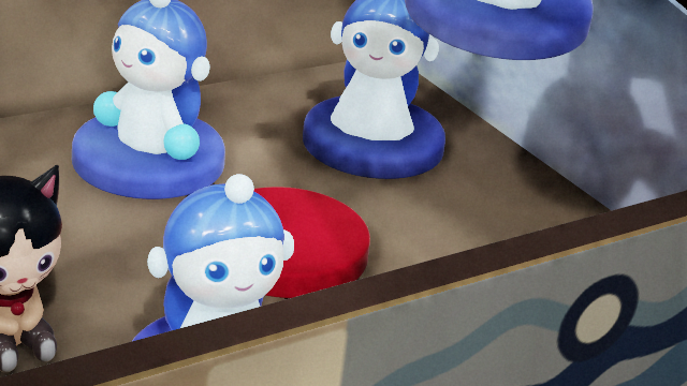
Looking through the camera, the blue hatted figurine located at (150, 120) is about 376 mm away.
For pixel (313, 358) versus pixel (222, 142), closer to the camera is pixel (313, 358).
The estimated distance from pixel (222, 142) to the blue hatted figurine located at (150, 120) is 26 mm.
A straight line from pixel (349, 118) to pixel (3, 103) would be 106 mm long.
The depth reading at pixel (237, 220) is 277 mm.
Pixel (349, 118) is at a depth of 403 mm.
